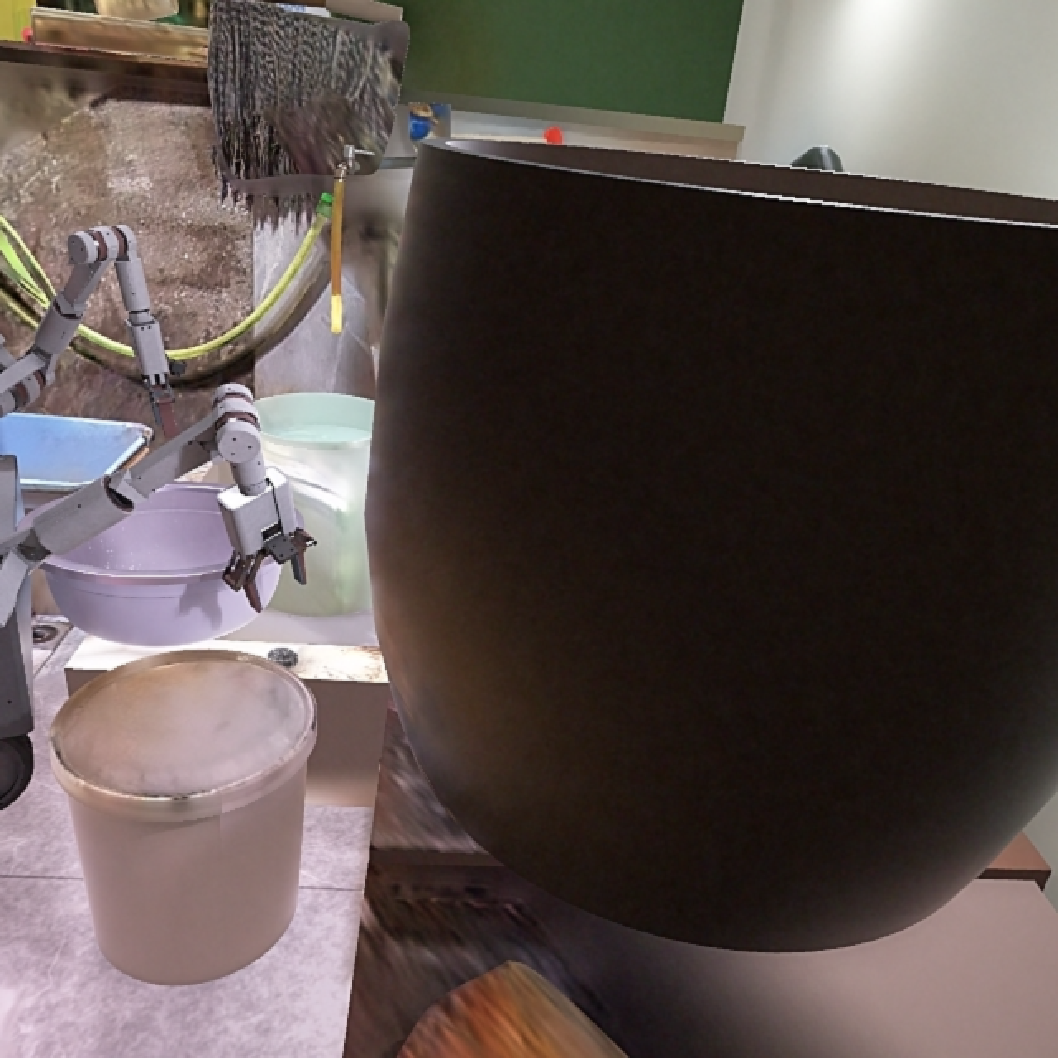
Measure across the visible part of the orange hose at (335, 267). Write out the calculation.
Actual size: about 29.3 cm
Opposite edges: (334, 332), (338, 182)
Apparent size = sqrt((338 - 334)^2 + (332 - 182)^2) = 150 px
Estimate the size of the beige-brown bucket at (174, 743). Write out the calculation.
Actual size: about 41.5 cm
Opposite edges: (162, 653), (243, 968)
Apparent size = sqrt((243 - 162)^2 + (968 - 653)^2) = 325 px
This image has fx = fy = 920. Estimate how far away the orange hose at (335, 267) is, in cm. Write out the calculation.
Depth = focal length * actual size / apparent size = 920 * 29.3 / 150 = 179.7 cm
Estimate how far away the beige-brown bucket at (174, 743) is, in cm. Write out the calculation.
Depth = focal length * actual size / apparent size = 920 * 41.5 / 325 = 117.5 cm
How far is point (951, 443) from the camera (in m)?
0.488
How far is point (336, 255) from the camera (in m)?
1.830
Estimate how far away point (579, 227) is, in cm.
51.4
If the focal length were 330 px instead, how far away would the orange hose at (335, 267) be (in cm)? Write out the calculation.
Depth = focal length * actual size / apparent size = 330 * 29.3 / 150 = 64.5 cm
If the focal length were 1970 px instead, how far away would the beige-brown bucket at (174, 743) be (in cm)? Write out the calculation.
Depth = focal length * actual size / apparent size = 1970 * 41.5 / 325 = 251.6 cm
